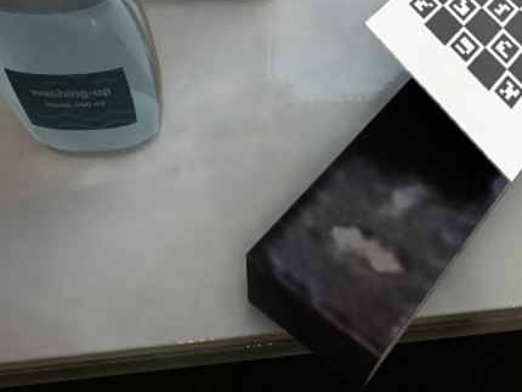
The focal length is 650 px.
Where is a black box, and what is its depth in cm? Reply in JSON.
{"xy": [353, 297], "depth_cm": 31.8}
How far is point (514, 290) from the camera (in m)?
0.402
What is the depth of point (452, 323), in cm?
40.0
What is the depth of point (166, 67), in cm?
46.4
